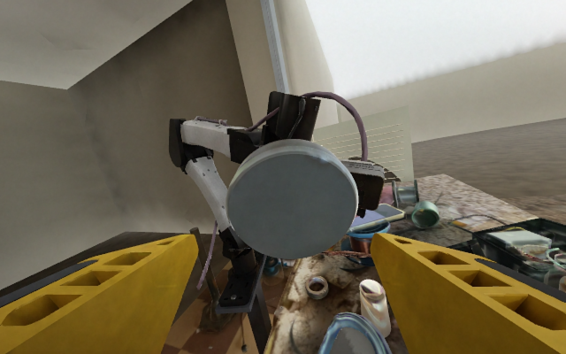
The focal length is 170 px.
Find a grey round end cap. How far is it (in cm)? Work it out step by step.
Location: (286, 196)
Edges: (247, 244), (336, 156)
Span in the image = √((336 − 247)² + (244 − 156)²) = 125 px
Actual span ≈ 7.7 cm
Depth = focal length × actual span / span in the image = 170 × 7.7 / 125 = 10.5 cm
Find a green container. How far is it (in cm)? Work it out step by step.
Location: (424, 217)
Edges: (425, 201), (425, 227)
Span in the image = 227 − 201 = 26 px
Actual span ≈ 8.2 cm
Depth = focal length × actual span / span in the image = 170 × 8.2 / 26 = 53.6 cm
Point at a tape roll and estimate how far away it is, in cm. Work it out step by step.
Location: (320, 295)
Edges: (305, 287), (328, 287)
Span in the image = 328 − 305 = 23 px
Actual span ≈ 4.9 cm
Depth = focal length × actual span / span in the image = 170 × 4.9 / 23 = 36.2 cm
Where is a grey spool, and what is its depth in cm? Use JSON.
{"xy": [413, 196], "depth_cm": 59.3}
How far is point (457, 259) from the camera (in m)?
0.062
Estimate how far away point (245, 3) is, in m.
1.222
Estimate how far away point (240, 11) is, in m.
1.246
